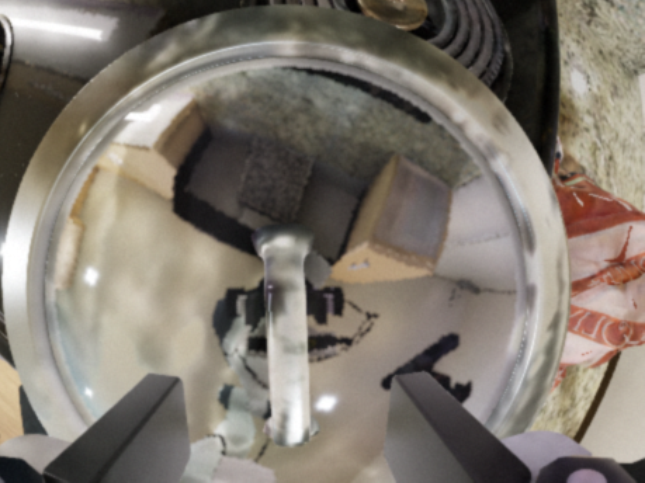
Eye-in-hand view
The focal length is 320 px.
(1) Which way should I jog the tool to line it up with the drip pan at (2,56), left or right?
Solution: Left!
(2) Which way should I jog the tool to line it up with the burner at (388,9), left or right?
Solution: Right!
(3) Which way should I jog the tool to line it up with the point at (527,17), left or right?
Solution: Right!
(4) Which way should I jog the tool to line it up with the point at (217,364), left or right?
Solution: Left!
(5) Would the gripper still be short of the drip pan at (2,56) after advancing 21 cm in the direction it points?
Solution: no
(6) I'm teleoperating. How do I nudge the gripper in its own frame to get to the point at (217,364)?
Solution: Shift 2.7 cm to the left, 1.2 cm down and 6.1 cm forward.
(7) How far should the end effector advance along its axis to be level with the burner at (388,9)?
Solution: It's 11.8 cm.
